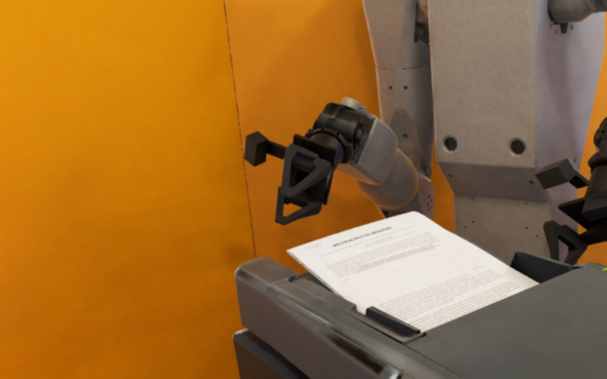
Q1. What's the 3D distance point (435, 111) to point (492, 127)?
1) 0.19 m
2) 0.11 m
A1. 2

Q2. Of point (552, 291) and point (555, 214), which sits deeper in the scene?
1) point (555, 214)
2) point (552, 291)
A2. 1

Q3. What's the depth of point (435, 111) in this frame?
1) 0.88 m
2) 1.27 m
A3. 2

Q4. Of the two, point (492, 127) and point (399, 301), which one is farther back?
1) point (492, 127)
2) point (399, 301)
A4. 1

